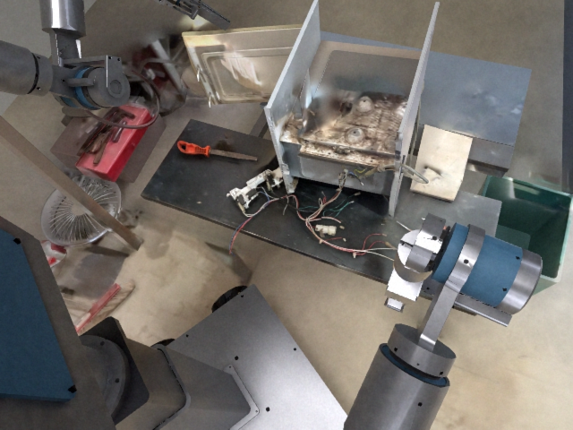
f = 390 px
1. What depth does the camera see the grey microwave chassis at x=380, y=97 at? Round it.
Relative to the camera, the grey microwave chassis at x=380, y=97 sits at a depth of 0.83 m.
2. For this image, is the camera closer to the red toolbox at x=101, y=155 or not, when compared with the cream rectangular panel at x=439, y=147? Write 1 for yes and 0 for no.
0
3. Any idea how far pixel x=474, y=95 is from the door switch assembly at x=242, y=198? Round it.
The vector from pixel x=474, y=95 to the door switch assembly at x=242, y=198 has a length of 0.71 m.
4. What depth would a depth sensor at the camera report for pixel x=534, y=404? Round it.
The picture puts pixel x=534, y=404 at a depth of 1.38 m.
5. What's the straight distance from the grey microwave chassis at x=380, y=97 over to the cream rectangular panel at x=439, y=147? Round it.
The distance of the grey microwave chassis at x=380, y=97 from the cream rectangular panel at x=439, y=147 is about 0.26 m.
